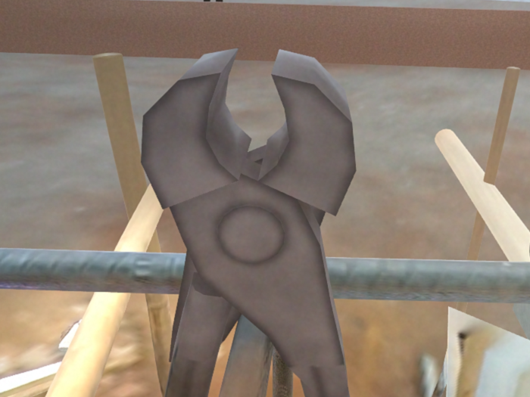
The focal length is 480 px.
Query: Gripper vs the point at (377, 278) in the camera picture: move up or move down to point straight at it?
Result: Down.
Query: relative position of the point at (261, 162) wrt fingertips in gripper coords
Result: Right by 0.002 m, up by 0.007 m, forward by 0.011 m.
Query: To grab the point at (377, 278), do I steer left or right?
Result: Right.
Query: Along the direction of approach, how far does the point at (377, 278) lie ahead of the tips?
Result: 0.052 m.
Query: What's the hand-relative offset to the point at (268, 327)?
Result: Right by 0.003 m, down by 0.023 m, forward by 0.006 m.
